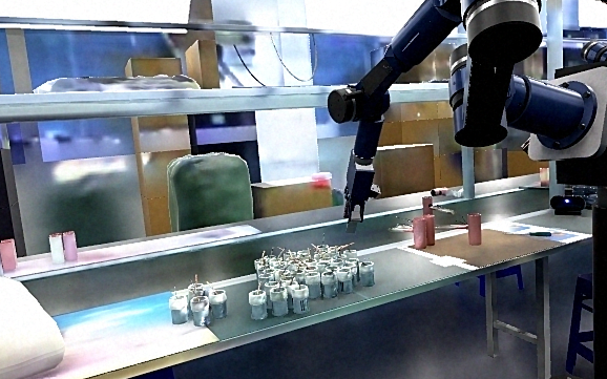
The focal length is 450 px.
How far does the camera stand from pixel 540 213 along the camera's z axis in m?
1.731

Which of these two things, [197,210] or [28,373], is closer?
[28,373]

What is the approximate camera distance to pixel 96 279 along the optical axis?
1.364 meters

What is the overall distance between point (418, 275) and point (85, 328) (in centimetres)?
78.0

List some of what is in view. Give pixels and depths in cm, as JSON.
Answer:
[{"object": "white rack post", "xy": [551, 25], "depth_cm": 170.7}]

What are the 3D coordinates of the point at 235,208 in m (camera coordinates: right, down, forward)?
(-0.409, 0.115, 2.713)

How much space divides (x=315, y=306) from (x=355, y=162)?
0.328 metres

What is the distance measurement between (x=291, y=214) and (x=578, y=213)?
1.196 meters

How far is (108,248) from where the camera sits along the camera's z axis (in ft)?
5.739

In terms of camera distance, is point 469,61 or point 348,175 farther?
point 348,175

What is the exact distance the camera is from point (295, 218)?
205.4 centimetres

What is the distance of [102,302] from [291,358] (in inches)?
57.63

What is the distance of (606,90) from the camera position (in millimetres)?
766

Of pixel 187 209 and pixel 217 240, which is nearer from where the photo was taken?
pixel 217 240

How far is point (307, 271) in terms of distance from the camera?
41.15 inches

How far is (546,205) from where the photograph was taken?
6.306 ft

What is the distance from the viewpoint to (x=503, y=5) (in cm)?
45.9

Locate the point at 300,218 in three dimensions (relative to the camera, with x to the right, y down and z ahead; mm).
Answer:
(-12, 134, 2043)
